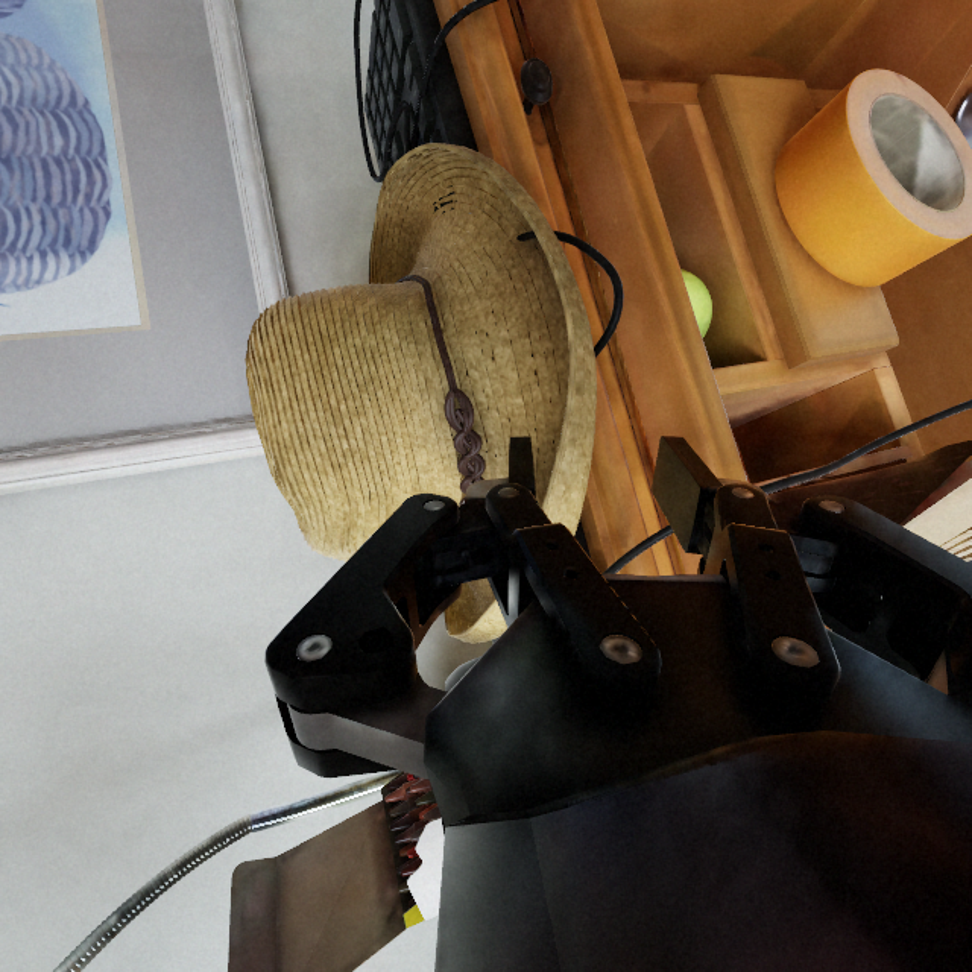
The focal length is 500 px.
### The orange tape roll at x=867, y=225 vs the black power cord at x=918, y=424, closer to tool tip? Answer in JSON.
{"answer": "black power cord"}

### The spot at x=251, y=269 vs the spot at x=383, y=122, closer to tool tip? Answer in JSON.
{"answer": "spot at x=383, y=122"}

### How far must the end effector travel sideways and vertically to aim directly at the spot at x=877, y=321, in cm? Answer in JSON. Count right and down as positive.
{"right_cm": 21.9, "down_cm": -1.2}

